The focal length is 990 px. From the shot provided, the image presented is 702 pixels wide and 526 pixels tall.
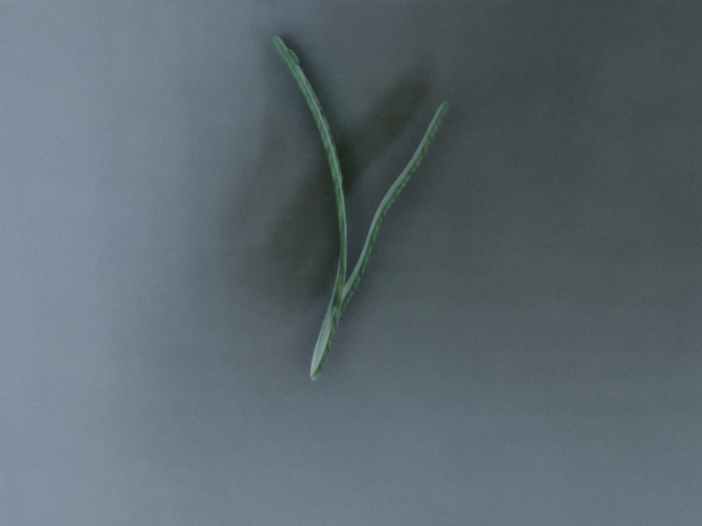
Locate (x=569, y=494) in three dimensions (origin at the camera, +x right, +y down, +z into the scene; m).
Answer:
(0.035, 0.037, 0.158)

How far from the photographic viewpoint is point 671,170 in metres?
0.13

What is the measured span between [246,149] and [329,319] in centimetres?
2.6

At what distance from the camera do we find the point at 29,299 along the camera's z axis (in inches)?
5.63

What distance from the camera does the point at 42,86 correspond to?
0.13 m

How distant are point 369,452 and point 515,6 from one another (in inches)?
2.83

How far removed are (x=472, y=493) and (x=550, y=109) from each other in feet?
0.21

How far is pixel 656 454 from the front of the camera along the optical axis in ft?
0.50

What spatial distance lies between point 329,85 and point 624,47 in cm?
3.7

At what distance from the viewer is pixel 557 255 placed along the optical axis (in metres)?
0.14

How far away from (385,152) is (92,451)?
0.07m

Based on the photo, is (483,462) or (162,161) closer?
(162,161)

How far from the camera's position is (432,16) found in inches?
4.79

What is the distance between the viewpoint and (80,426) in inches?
6.06

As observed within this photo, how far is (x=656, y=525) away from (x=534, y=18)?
0.09 m

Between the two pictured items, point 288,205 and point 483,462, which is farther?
point 483,462

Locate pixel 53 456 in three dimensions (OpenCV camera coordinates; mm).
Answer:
(-47, 31, 157)

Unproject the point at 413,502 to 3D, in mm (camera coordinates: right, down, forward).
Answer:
(10, 39, 160)

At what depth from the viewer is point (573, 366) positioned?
0.479 feet

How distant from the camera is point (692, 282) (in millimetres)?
139
